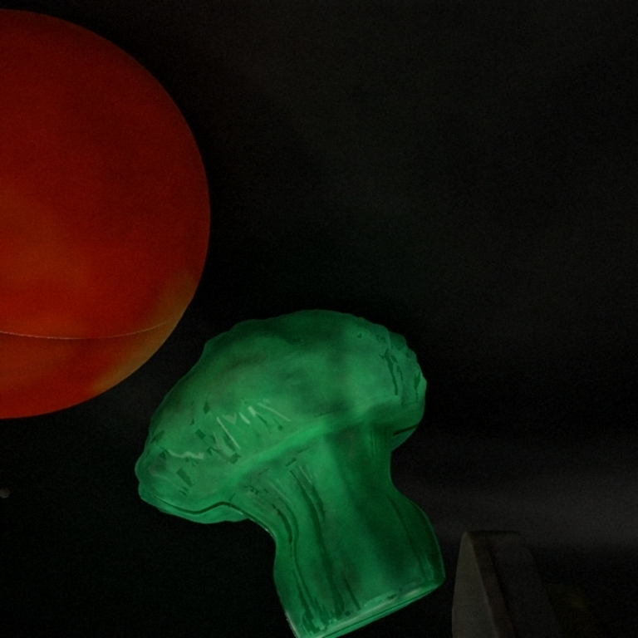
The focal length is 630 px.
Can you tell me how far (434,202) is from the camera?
10.9 centimetres

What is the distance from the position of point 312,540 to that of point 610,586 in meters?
0.084

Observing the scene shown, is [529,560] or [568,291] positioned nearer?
[529,560]

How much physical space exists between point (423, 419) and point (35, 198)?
0.111 metres

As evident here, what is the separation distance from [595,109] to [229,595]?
12.6 centimetres

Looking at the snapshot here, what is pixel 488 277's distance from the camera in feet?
0.387

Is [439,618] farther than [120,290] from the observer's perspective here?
Yes

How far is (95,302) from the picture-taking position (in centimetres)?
7.0

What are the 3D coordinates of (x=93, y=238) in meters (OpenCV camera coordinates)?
(-0.024, -0.009, 0.068)

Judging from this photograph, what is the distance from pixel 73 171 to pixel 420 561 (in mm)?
78

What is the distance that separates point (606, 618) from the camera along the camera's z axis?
143mm

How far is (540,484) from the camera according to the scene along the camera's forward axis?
0.154 m

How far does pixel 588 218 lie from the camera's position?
0.346 feet

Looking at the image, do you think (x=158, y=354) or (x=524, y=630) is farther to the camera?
(x=158, y=354)

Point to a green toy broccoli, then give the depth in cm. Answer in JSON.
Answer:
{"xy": [330, 389], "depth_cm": 10.2}

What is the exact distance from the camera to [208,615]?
0.144m

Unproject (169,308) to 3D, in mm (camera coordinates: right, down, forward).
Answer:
(-20, -1, 83)

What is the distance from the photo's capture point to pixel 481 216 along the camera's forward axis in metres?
0.109
